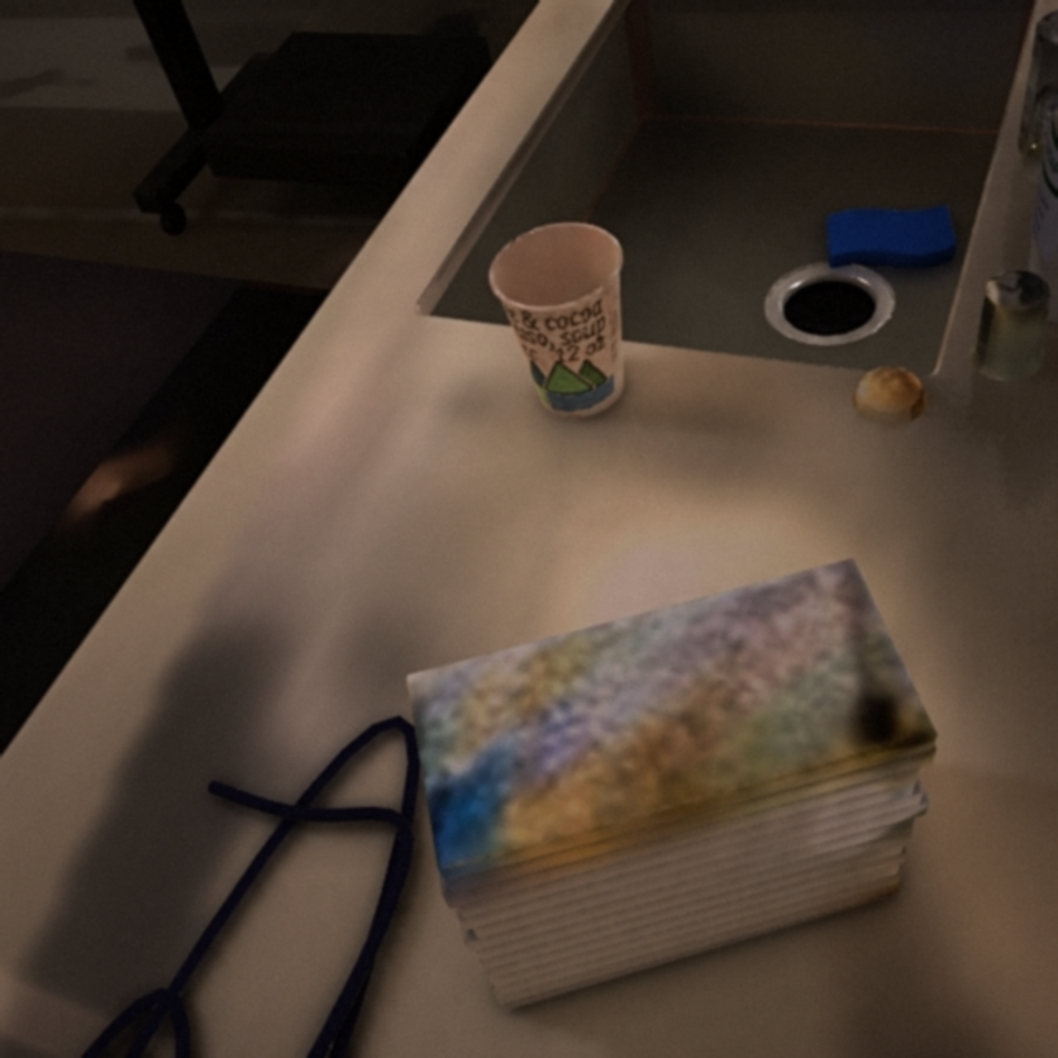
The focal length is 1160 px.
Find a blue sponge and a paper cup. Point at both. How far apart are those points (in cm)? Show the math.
Blue sponge: pixel (860, 243), depth ≈ 112.0 cm
Paper cup: pixel (576, 329), depth ≈ 75.0 cm
Offset in the image plane ≈ 32.4 cm
Depth offset = 112.0 - 75.0 = 37.0 cm
Total distance = √(offset in the image plane² + depth offset²) = √(32.4² + 37.0²) = 49.2 cm
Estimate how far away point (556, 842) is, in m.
0.44
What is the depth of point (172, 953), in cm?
62.6
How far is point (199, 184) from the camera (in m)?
2.80
